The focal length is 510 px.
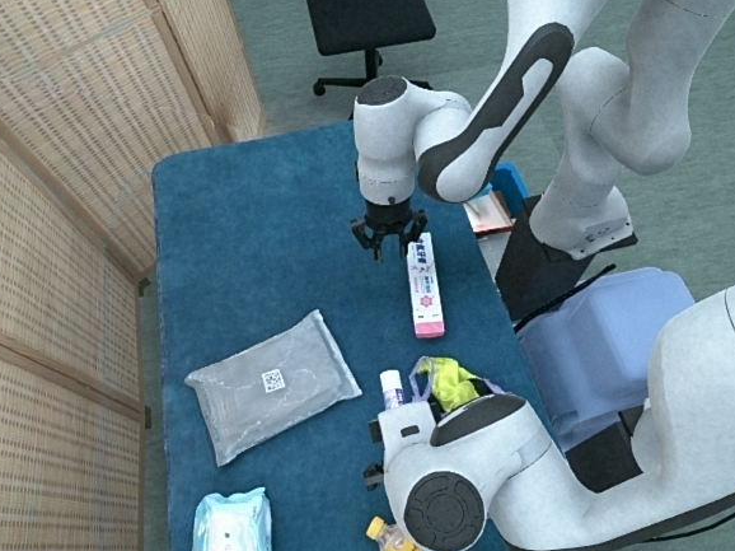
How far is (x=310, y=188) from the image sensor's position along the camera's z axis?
1213 millimetres

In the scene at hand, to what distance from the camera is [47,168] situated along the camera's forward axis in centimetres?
136.7

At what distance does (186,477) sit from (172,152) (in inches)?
41.62

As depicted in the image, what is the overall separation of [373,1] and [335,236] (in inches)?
47.43

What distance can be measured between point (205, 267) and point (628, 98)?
87.1cm

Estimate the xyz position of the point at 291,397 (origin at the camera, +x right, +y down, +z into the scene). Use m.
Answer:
(-0.139, 0.226, 0.942)

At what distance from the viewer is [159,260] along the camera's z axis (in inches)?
44.78

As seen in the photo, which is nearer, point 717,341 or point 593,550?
point 717,341

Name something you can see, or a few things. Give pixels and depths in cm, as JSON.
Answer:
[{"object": "grey bag", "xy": [318, 374], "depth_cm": 96.4}, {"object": "toothpaste box", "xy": [431, 312], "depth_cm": 99.9}]

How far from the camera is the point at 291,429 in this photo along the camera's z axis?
94.5 centimetres

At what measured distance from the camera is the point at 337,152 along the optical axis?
1264mm

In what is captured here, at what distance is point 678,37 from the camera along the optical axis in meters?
0.664

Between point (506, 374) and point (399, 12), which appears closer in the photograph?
point (506, 374)

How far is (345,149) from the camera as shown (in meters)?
1.267

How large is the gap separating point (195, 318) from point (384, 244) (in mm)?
430

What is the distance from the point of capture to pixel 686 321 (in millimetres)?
363

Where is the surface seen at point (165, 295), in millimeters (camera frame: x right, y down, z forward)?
(-427, 43, 1094)

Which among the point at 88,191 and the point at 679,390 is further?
the point at 88,191
